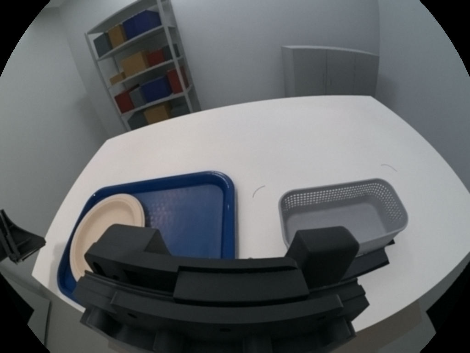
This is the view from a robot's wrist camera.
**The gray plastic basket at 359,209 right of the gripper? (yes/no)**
Yes.

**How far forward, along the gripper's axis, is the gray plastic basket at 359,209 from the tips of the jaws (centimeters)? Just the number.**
9.0

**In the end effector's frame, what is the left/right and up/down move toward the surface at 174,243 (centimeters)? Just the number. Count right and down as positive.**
-9.1, 7.3

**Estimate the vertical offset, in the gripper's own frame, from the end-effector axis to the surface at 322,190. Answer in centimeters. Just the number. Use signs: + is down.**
-2.4

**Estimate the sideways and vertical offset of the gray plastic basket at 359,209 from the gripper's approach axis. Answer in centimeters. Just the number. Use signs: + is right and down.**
21.7, 1.4

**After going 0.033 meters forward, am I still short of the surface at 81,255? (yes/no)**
Yes.

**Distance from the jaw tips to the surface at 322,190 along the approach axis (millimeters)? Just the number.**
93

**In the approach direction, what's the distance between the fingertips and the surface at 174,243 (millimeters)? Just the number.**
95

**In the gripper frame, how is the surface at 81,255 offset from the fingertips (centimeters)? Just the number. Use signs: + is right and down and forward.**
-32.5, 12.6, 6.6

